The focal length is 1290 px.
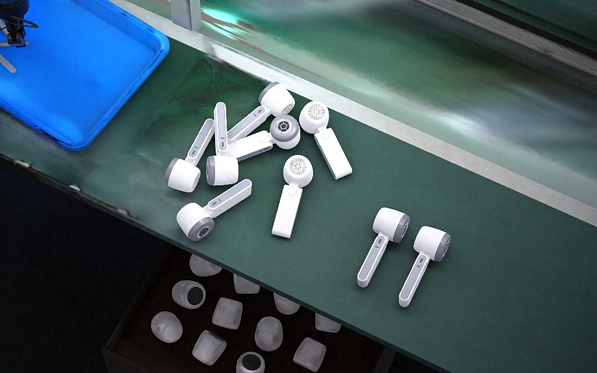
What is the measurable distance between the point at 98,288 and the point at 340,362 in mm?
814

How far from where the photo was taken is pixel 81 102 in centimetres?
272.4

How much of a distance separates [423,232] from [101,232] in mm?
1165

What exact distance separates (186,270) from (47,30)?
616 mm

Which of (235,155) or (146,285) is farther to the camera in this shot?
(146,285)

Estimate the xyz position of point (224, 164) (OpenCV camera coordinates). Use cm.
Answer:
(-15.0, -4.5, 260.4)

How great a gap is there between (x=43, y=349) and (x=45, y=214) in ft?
1.244

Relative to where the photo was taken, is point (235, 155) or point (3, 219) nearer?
point (235, 155)

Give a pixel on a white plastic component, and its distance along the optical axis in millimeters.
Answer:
[385,220], 2561 millimeters

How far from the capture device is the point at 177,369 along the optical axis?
2813 mm

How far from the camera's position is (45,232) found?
3420mm

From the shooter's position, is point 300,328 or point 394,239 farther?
point 300,328

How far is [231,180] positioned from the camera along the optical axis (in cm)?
261.7

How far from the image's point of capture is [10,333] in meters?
3.292

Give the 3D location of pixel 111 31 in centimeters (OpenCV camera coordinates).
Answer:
(-40.7, -33.8, 280.6)

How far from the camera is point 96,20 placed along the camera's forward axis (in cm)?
281.8

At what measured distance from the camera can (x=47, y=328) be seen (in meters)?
3.300

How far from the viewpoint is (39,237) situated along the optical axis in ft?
11.200
